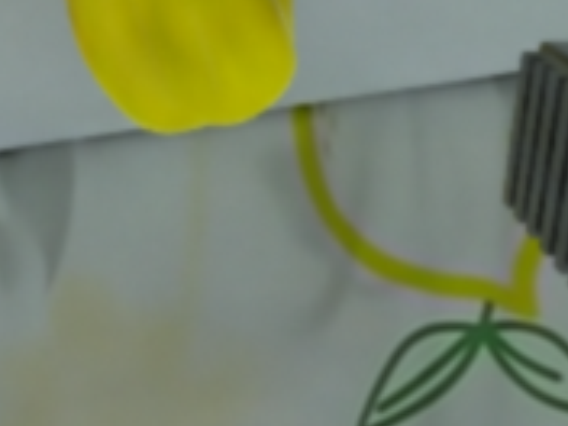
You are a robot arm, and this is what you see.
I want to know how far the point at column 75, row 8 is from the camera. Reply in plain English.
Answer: Roughly 20.5 centimeters.
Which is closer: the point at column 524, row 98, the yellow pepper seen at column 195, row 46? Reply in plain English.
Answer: The point at column 524, row 98 sits closer.
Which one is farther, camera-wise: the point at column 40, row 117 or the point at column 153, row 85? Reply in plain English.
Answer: the point at column 40, row 117
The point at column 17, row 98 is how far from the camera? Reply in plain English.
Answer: It's 35.0 centimeters away.
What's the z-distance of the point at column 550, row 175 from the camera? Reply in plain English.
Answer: It's 8.7 centimeters away.
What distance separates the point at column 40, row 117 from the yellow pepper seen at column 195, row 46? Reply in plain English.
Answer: approx 19.4 centimeters
